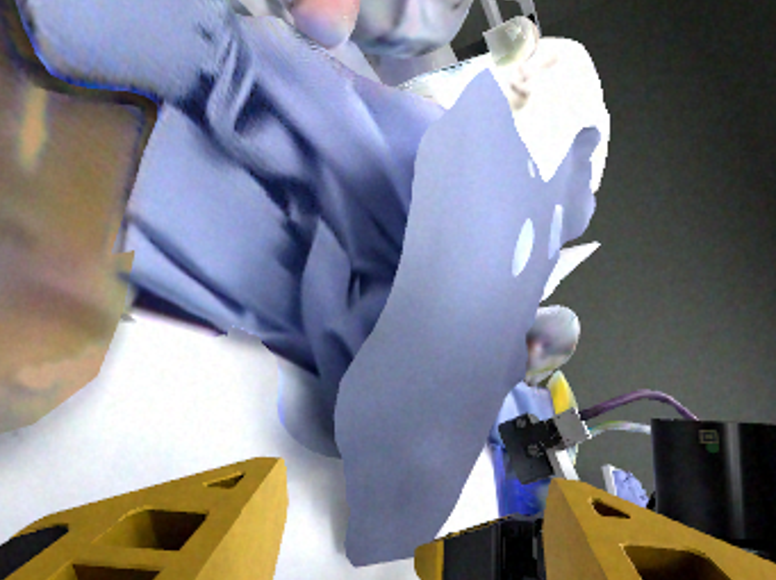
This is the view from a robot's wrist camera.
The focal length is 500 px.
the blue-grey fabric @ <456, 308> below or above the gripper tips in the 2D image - above
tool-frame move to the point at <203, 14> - left 13.3 centimetres, up 9.3 centimetres, forward 24.2 centimetres
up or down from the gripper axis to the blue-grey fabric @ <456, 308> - down
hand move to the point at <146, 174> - left 13.8 centimetres, up 2.0 centimetres, forward 16.2 centimetres
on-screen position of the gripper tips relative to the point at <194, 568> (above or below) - above
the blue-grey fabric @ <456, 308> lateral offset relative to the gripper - right 1.8 centimetres
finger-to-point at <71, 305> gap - 16.4 centimetres
